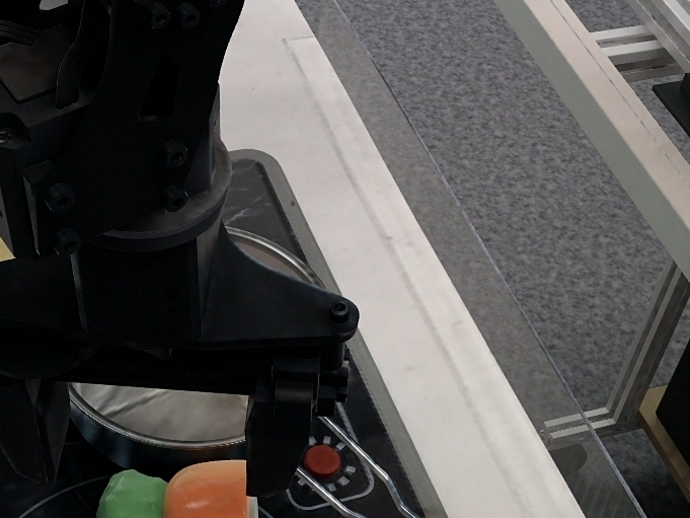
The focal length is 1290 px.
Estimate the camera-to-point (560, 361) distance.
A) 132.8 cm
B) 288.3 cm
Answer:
A) 132.8 cm
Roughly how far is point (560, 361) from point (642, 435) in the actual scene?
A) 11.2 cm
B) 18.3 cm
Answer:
A) 11.2 cm
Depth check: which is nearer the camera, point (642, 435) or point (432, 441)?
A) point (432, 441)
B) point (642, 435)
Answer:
A) point (432, 441)
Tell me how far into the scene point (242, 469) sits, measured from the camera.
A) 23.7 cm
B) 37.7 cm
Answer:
B) 37.7 cm
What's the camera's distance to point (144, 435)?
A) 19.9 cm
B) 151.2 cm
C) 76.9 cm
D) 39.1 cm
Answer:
D) 39.1 cm
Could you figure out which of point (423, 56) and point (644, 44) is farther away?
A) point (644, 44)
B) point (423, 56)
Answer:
B) point (423, 56)
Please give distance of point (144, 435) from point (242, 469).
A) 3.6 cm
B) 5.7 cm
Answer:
A) 3.6 cm
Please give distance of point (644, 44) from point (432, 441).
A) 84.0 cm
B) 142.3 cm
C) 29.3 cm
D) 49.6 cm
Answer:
C) 29.3 cm
